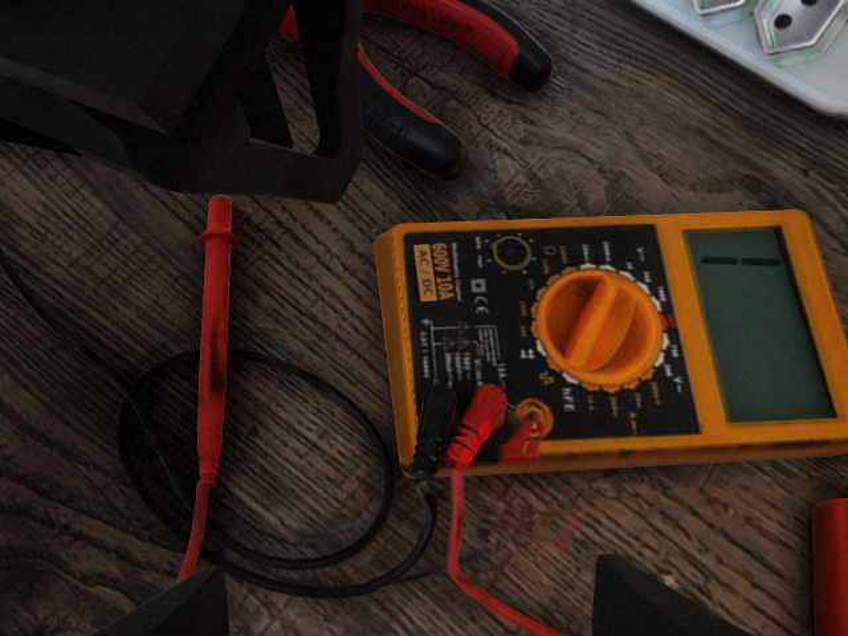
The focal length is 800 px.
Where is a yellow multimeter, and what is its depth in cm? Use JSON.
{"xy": [761, 362], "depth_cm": 21.9}
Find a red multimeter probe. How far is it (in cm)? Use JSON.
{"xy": [212, 374], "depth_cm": 22.4}
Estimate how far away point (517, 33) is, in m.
0.27
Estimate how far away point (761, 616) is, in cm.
21.2
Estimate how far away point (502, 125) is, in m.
0.27
